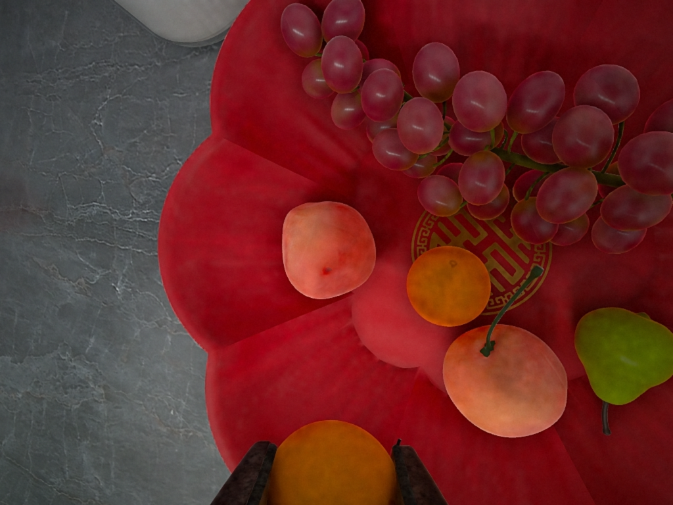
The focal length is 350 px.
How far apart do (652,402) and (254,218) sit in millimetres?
177

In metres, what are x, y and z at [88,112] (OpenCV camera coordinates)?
(-0.153, -0.087, 0.215)

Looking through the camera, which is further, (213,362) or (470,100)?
(213,362)

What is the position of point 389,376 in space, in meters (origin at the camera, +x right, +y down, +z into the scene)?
(0.025, 0.059, 0.165)

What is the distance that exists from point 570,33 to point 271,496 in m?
0.180

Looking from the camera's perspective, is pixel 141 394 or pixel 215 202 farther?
pixel 141 394

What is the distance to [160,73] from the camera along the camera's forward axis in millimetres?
203

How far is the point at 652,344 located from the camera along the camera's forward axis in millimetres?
117

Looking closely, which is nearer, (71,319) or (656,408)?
(656,408)

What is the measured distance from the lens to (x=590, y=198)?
102 mm

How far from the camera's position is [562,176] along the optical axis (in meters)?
0.104

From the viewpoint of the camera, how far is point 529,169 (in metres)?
0.154

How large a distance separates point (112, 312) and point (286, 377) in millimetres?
127

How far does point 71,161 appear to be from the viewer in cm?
21.8

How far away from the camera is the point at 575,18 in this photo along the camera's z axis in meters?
0.130

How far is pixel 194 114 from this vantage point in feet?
0.648

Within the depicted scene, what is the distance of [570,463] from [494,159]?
118 millimetres
